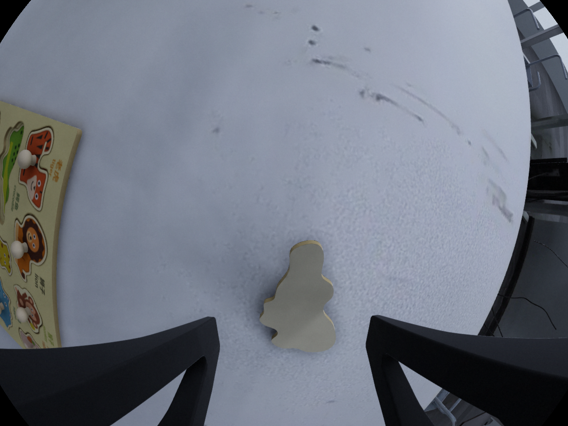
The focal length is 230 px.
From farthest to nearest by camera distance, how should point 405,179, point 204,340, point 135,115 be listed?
point 405,179
point 135,115
point 204,340

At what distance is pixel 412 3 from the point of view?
11.2 centimetres

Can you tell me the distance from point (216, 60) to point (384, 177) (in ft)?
0.374

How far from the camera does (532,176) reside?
74.3cm

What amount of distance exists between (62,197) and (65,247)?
0.106 ft

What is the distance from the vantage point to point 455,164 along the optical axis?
0.410 feet

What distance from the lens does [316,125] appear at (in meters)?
0.112

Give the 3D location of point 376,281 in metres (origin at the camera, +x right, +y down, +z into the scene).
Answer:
(0.055, 0.041, 0.124)

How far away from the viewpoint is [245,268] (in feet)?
0.372

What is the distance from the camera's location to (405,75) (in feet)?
0.379

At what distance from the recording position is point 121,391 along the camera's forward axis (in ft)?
0.070

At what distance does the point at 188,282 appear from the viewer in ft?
0.362

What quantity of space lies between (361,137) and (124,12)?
186 mm

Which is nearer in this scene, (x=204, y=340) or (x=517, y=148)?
(x=204, y=340)

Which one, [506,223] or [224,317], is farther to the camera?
[506,223]

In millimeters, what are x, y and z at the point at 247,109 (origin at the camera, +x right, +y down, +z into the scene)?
(-19, -52, 107)

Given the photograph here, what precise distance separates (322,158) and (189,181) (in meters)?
0.068

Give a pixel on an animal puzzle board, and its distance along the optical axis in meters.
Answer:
(68, 144), 0.089 meters
